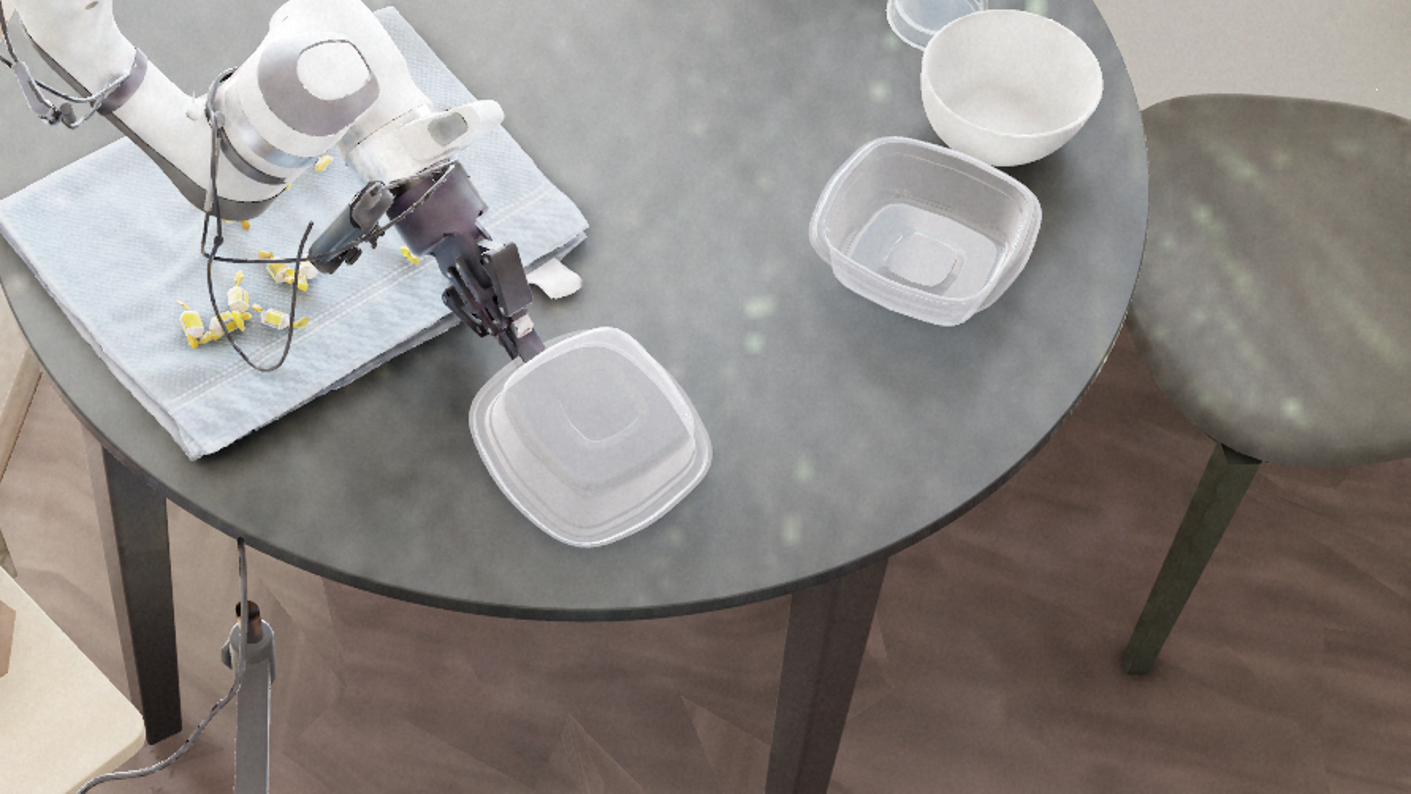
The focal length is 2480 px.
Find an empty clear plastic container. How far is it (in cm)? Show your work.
Position in the image: (916, 262)
Opposite edges: (828, 181), (1016, 275)
Apparent span = √((1016 - 828)² + (275 - 181)²) = 210 px
Real span ≈ 18.3 cm
Distance from the camera = focal length · real span / apparent span = 2480 · 18.3 / 210 = 216.1 cm
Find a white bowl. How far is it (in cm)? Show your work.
Position in the image: (1036, 94)
Opposite edges: (922, 87), (1102, 87)
Apparent span = 1102 - 922 = 180 px
Real span ≈ 16.4 cm
Distance from the camera = focal length · real span / apparent span = 2480 · 16.4 / 180 = 226.0 cm
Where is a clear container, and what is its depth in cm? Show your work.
Position in the image: (581, 484)
Opposite edges: (508, 497), (671, 375)
Apparent span = √((671 - 508)² + (497 - 375)²) = 204 px
Real span ≈ 16.4 cm
Distance from the camera = focal length · real span / apparent span = 2480 · 16.4 / 204 = 199.4 cm
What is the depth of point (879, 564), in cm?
213.7
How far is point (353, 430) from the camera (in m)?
2.045
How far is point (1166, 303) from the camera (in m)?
2.545
